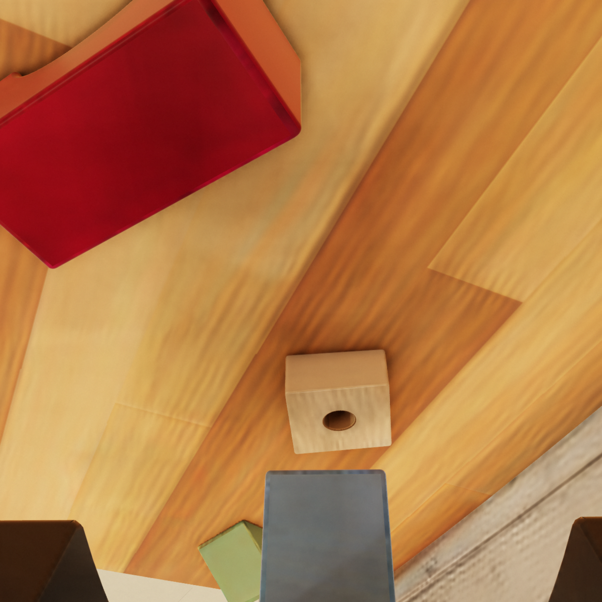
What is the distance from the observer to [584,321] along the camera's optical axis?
19.2cm

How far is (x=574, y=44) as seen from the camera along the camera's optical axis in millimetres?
138

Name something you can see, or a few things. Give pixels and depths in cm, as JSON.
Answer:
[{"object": "wooden block", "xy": [357, 398], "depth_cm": 19.3}]

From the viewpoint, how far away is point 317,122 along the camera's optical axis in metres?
0.150

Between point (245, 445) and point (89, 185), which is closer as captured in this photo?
point (89, 185)

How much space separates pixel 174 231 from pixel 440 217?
0.213 ft

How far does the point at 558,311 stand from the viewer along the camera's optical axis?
0.620 ft

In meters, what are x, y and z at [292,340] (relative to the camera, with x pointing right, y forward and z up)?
(-0.002, 0.197, -0.011)

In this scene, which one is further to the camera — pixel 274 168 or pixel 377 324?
pixel 377 324

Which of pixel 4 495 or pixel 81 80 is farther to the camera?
pixel 4 495

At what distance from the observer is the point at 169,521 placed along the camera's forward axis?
0.870 ft

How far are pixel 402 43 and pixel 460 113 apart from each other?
0.067ft

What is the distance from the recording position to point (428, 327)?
0.193 metres

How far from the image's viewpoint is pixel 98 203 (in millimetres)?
128

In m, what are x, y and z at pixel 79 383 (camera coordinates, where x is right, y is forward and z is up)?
(-0.067, 0.209, -0.025)

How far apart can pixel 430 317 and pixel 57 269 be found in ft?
0.327

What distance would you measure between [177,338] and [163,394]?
0.026 metres

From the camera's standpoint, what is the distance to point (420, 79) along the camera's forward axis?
0.470ft
